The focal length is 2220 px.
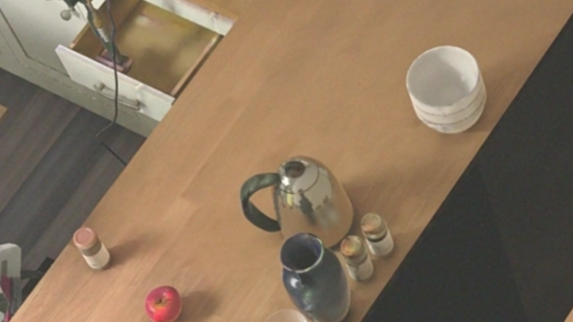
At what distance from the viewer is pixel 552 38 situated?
4687 millimetres

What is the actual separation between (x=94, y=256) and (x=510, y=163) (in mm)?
1452

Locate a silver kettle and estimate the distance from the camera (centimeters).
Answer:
(329,218), 445.5 centimeters

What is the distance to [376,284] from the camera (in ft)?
14.669

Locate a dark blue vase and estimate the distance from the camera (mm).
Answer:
(327, 278), 4278 mm

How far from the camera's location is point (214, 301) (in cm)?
454.1

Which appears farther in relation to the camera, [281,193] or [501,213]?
[501,213]

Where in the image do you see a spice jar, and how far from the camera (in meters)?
(361, 271), 4.440 meters

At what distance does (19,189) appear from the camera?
598.6 centimetres

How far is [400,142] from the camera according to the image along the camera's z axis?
4.639 m

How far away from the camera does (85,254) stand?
15.064 ft

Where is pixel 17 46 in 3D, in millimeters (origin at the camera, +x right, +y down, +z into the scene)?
(-716, -305, 5935)

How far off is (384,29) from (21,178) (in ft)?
5.093

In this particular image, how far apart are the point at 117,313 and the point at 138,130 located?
138.9cm

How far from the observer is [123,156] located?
5963 mm

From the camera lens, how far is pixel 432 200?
4.545m

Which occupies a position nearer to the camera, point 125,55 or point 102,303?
point 102,303

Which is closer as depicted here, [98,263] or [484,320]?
[98,263]

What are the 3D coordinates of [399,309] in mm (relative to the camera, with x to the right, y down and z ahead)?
(235, 310, 4640)

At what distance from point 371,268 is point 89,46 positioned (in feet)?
3.491

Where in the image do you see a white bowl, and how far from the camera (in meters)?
[457, 85], 4.593 meters
